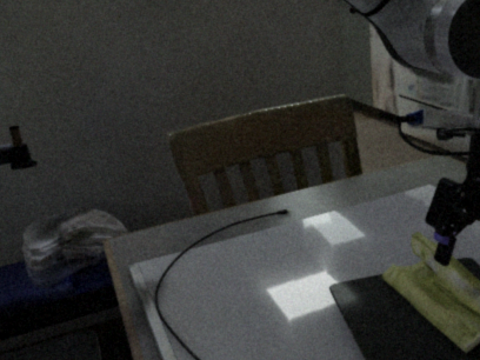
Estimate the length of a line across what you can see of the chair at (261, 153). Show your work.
True span ≈ 42.6 cm
Edges: (177, 174), (356, 130)
Span in the image = √((356 - 177)² + (174 - 130)²) = 184 px
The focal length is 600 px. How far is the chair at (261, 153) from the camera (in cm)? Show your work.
Distance from the camera = focal length × true span / span in the image = 600 × 42.6 / 184 = 138.9 cm
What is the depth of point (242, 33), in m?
1.974
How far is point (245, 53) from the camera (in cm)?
199.8
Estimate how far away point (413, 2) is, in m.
0.678
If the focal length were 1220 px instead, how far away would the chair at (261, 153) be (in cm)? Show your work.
Distance from the camera = focal length × true span / span in the image = 1220 × 42.6 / 184 = 282.5 cm
